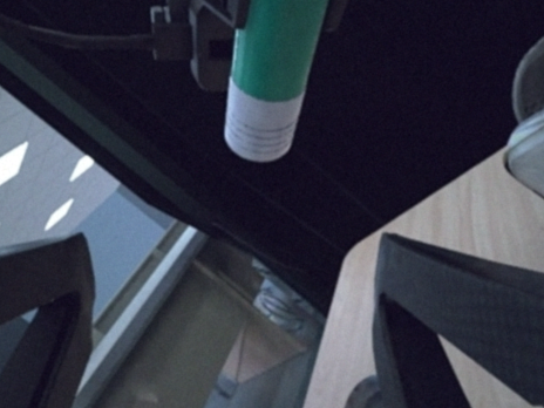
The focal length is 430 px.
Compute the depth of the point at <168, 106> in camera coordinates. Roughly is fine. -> 145cm
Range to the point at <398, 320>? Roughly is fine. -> 7cm
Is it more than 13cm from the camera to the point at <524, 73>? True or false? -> True
